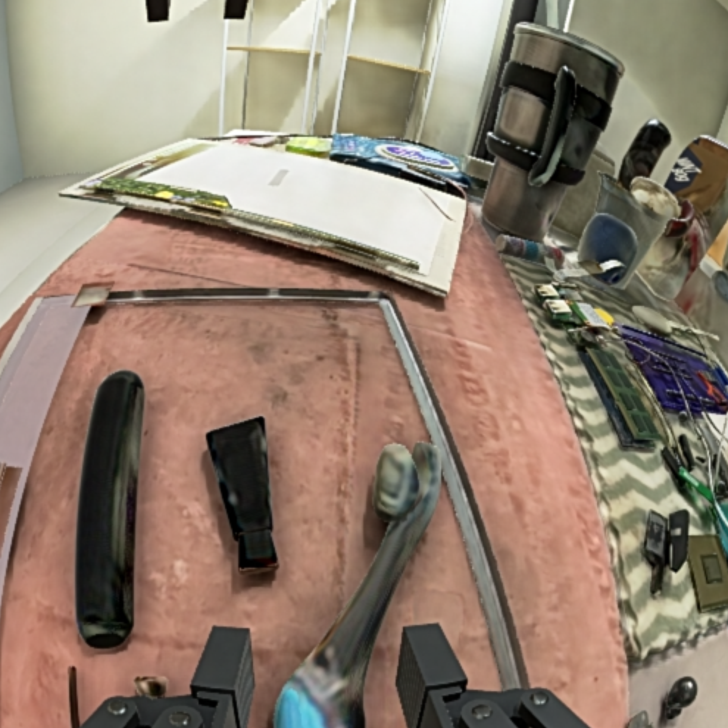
Any idea how far the silver curved handle at (328, 709) is from the small black clip at (659, 536)?
[A] 15.4 centimeters [B] 49.9 centimeters [C] 8.6 centimeters [D] 27.7 centimeters
Answer:
[A]
Which lies at a shorter distance from the camera: the silver metal tumbler at (534, 112) or the spot at (652, 371)?
[A] the silver metal tumbler at (534, 112) [B] the spot at (652, 371)
Answer:
[B]
Check whether the distance from the camera to the small black clip at (659, 536) exceeds 30 centimeters.
[A] No [B] Yes
Answer:
[A]
Need to know if the silver curved handle at (328, 709) is further from the camera than the white rectangular panel at (299, 203).
[A] Yes [B] No
Answer:
[B]
Tell me how far into the scene the spot at (619, 487) sits, measured from the camera.
[A] 9.5 centimeters [B] 15.1 centimeters
Answer:
[B]
how far away is the spot at (44, 711) from the camera in this shot
[A] 17.9 centimeters [B] 9.4 centimeters [C] 4.9 centimeters [D] 2.6 centimeters
Answer:
[C]
Tell me the depth offset from the spot at (497, 464) to the spot at (452, 368).
[A] 3.6 centimeters [B] 1.9 centimeters
Answer:
[A]
